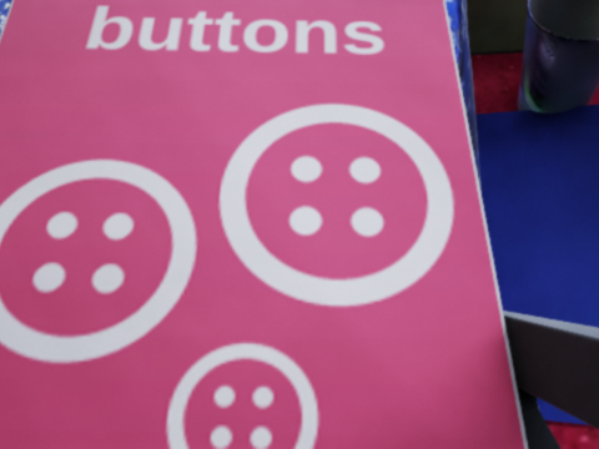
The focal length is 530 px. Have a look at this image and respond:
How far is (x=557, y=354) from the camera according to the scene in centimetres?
6.5

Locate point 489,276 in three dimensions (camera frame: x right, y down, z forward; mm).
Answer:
(29, 8, 81)

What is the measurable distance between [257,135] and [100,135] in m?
0.027

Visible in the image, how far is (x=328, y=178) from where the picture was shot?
0.293 ft

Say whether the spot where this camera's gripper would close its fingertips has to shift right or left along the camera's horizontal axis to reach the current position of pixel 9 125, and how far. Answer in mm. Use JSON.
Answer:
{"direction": "left", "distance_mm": 37}

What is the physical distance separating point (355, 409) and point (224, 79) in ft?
0.205

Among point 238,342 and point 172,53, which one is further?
point 172,53

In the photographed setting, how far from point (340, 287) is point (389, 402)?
0.018 meters

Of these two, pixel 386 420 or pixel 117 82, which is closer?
pixel 386 420

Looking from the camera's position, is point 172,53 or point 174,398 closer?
point 174,398

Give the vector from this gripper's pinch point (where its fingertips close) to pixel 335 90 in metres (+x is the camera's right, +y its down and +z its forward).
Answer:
(0.020, -0.046, 0.002)

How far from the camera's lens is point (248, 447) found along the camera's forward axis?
7.0 cm

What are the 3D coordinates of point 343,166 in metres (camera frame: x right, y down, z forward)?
(0.008, -0.010, 0.090)

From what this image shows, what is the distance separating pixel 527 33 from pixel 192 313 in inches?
16.07

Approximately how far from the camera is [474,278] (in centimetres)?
8.1

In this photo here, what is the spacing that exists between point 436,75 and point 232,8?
1.69 inches

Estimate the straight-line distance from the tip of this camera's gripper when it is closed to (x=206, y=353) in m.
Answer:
0.021

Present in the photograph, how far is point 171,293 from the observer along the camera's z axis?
0.080 metres

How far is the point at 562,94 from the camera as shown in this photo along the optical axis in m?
0.418

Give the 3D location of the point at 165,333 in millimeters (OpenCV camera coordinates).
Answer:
(-19, 16, 77)

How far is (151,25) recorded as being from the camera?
10.5cm

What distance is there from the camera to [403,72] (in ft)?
0.328

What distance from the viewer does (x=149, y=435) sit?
0.232ft

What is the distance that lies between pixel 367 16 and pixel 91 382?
83 mm
